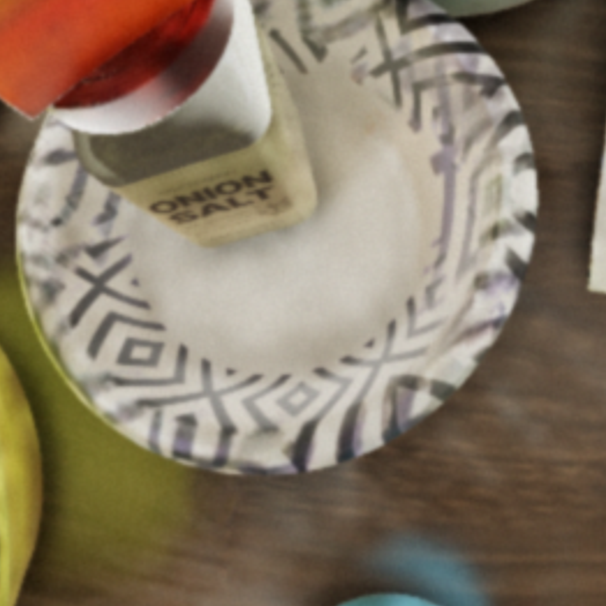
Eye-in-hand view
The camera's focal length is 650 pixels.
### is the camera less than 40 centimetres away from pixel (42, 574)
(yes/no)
Yes

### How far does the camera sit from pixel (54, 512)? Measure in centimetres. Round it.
About 22 centimetres

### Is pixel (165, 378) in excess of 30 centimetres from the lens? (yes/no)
No

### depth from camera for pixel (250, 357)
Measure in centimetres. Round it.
About 20 centimetres

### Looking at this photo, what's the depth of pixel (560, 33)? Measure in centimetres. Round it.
About 20 centimetres

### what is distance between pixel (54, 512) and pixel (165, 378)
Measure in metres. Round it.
About 0.08 metres

